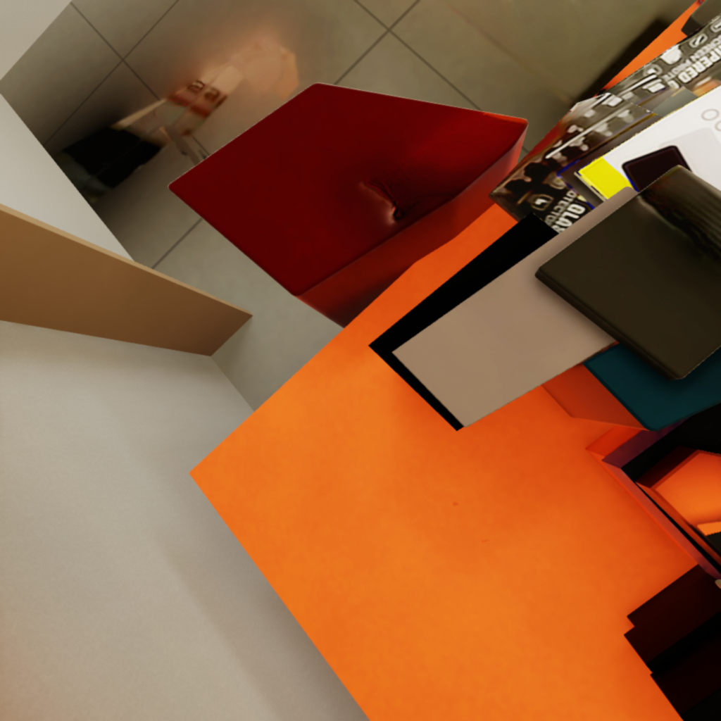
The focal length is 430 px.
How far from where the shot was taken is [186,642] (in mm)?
501

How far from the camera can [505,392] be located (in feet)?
0.771

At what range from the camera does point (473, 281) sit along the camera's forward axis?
0.255 metres

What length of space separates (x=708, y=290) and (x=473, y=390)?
12.0 cm

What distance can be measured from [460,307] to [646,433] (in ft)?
0.539

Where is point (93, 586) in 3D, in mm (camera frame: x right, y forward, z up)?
(-285, 462, -242)

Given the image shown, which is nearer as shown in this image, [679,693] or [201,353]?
[679,693]

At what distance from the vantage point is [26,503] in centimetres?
47.1

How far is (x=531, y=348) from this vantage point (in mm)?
235

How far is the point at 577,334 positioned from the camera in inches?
9.08

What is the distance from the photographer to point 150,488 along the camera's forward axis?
0.639 meters

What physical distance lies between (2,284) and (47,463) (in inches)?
10.63

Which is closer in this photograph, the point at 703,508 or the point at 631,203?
the point at 631,203

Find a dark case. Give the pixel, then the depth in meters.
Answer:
(670, 267), 0.212 meters

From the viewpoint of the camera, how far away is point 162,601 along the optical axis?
51.5 cm

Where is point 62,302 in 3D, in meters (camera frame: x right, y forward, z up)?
(-0.484, 0.700, 0.094)

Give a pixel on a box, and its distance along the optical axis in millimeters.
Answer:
(494, 350), 238 millimeters

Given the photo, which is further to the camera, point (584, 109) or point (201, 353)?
point (201, 353)

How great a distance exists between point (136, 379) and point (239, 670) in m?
0.534
